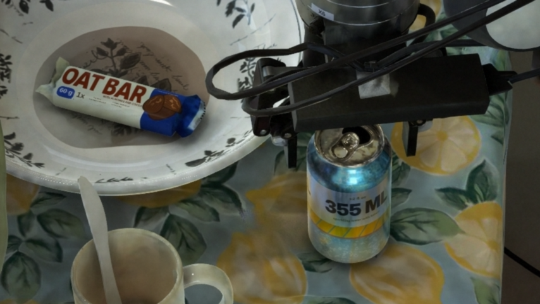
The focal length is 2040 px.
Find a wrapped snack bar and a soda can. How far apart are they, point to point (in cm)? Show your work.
Wrapped snack bar: pixel (119, 101), depth ≈ 170.2 cm
Soda can: pixel (351, 201), depth ≈ 156.6 cm
Difference in the image plane ≈ 20.8 cm
Depth difference = 170.2 - 156.6 = 13.6 cm
Distance = √(difference in the image plane² + depth difference²) = √(20.8² + 13.6²) = 24.9 cm
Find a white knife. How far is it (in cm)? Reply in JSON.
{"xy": [93, 204], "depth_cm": 151.0}
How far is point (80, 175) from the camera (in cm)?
166.3
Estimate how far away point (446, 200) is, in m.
1.677
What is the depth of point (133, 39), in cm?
177.5
